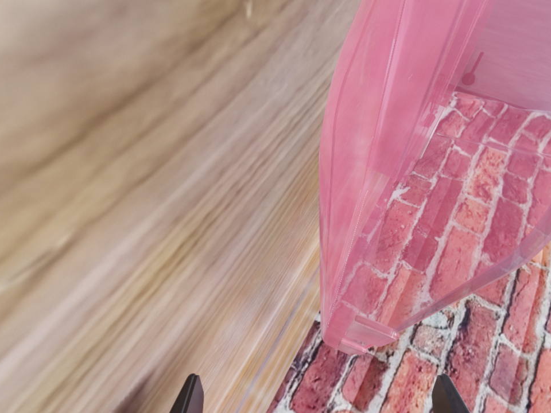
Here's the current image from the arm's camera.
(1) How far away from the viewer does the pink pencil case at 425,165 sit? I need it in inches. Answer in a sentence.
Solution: From the look of it, the pink pencil case at 425,165 is 1.0 inches from the camera.
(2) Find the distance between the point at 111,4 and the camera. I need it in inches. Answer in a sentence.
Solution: From the lens, the point at 111,4 is about 1.9 inches away.
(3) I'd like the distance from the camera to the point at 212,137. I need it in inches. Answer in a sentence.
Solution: Seen from the camera, the point at 212,137 lies at a depth of 3.2 inches.
